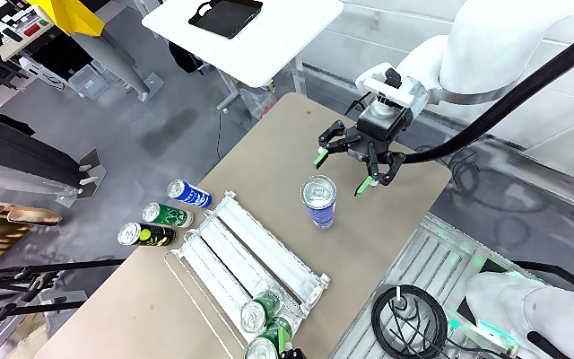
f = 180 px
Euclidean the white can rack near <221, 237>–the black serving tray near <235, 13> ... 1192 millimetres
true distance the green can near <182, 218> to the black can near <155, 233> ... 74 millimetres
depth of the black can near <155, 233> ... 504 millimetres
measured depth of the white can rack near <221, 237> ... 535 millimetres
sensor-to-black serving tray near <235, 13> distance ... 1003 millimetres
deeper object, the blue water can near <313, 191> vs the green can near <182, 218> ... the green can
